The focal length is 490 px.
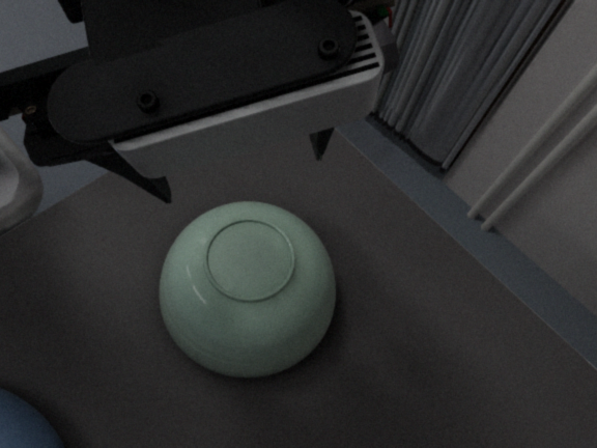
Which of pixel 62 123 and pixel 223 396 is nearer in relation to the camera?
pixel 62 123

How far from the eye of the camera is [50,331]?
1.141ft

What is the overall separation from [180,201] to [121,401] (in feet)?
0.536

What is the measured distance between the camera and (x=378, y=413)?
1.139ft

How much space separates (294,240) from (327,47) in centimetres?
22.7

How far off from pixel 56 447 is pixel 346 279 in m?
0.232

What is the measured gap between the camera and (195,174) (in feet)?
1.397

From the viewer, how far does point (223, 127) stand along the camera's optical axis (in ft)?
0.412

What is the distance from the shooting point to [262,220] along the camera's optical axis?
1.128ft

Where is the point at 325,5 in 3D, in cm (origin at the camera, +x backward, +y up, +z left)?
(-12.8, 5.6, -0.7)

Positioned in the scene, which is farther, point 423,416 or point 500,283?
point 500,283

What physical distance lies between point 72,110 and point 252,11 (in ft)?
0.174

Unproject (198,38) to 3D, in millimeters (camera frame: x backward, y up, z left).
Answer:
(-126, 48, 26)

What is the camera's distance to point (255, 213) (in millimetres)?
352

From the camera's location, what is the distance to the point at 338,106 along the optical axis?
0.439ft

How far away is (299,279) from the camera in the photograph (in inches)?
13.00

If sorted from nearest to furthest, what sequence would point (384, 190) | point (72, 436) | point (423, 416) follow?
1. point (72, 436)
2. point (423, 416)
3. point (384, 190)
